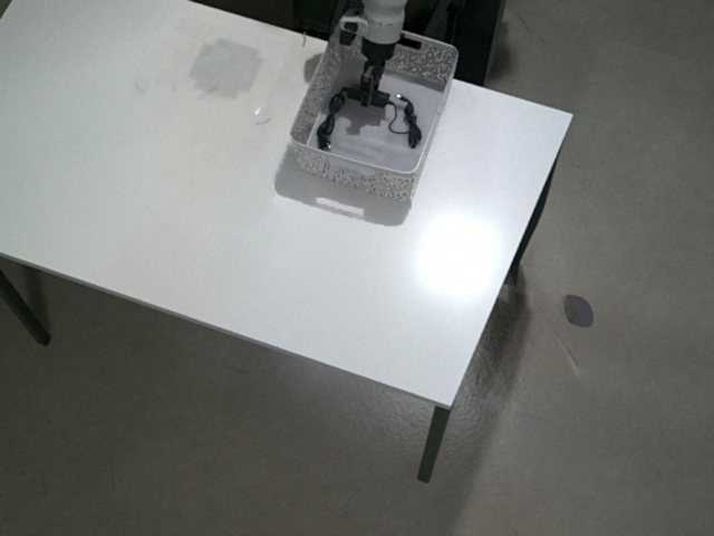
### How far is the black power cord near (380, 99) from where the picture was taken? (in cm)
About 226 cm.

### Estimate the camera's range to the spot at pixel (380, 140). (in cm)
About 230 cm.

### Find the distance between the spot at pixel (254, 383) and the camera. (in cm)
About 285 cm.

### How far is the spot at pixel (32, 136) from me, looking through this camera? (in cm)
About 230 cm.

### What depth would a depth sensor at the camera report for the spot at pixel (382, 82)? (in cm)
About 236 cm.

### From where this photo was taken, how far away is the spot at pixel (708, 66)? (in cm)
About 331 cm.

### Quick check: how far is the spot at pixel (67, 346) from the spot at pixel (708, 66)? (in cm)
About 221 cm.

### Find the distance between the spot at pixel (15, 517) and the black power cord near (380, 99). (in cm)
About 148 cm.

